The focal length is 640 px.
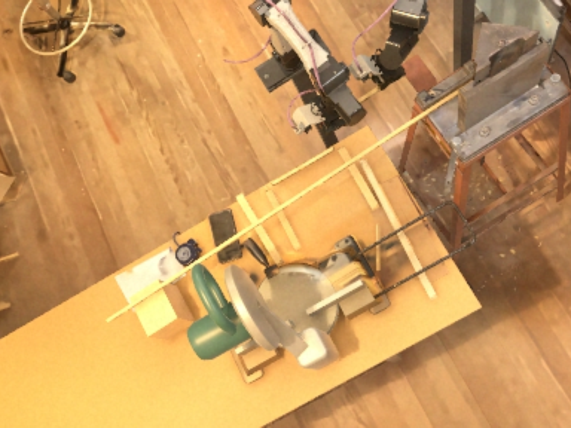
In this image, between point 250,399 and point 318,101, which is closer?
point 318,101

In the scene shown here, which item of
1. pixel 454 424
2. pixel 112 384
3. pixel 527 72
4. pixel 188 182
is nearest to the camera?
pixel 527 72

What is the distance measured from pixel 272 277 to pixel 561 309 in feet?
4.11

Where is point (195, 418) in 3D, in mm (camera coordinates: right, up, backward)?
(-264, -599, -1871)

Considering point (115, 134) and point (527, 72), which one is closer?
point (527, 72)

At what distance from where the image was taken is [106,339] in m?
2.00

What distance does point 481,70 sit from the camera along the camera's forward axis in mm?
1480

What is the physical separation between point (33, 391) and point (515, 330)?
1752mm

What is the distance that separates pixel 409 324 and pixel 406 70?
105.9cm

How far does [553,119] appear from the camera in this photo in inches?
104.18

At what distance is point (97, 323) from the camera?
2.02m

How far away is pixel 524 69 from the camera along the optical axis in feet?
5.14

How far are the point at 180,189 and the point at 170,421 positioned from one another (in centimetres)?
132.3

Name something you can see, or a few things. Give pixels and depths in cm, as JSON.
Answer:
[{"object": "benchtop mitre saw", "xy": [307, 311], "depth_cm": 176.1}, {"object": "tan slab", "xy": [408, 210], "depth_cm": 187.3}, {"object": "metal stand", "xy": [476, 122], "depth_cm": 171.9}]

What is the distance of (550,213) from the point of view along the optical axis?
2.56 meters

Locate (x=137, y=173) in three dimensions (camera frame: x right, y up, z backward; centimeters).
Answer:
(-71.0, 19.6, -306.1)

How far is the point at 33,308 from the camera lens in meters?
3.01

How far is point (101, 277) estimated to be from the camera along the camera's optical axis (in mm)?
2966
